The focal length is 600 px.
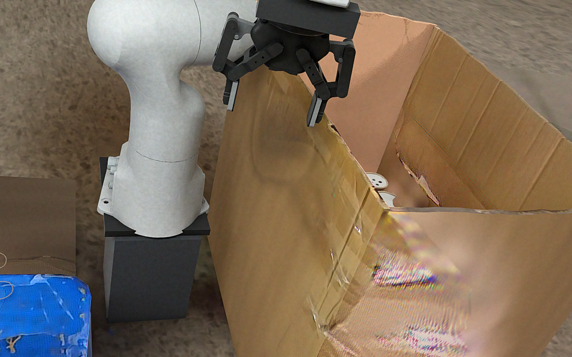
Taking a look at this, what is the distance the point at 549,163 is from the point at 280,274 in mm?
463

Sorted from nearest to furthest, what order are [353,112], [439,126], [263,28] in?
[263,28] → [439,126] → [353,112]

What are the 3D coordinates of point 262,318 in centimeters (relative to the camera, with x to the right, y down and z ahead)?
(-3.8, 22.3, 95.1)

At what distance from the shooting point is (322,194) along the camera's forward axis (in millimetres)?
769

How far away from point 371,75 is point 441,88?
0.15 metres

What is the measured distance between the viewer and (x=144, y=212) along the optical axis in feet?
3.12

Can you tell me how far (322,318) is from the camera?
0.76 m

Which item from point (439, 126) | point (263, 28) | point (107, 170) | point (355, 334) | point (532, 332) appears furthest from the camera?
point (439, 126)

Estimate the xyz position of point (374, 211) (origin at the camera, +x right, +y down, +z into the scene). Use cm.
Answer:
(9.7, 3.6, 65.7)

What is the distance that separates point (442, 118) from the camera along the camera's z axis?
1202 mm

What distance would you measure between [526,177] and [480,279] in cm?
31.9

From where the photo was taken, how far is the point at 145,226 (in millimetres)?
961

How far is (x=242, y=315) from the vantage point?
3.420ft

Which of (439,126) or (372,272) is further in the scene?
(439,126)

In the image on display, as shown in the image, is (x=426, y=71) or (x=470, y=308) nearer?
(x=470, y=308)

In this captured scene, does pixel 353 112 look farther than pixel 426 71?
Yes

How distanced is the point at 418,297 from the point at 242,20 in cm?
39.3

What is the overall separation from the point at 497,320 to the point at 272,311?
1.061ft

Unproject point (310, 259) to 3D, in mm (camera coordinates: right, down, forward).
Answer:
(33, 108, 794)

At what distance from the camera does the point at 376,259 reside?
2.243 ft

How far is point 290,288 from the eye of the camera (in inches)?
33.54

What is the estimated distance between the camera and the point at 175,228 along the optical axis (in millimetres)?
980

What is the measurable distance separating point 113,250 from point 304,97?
0.41m
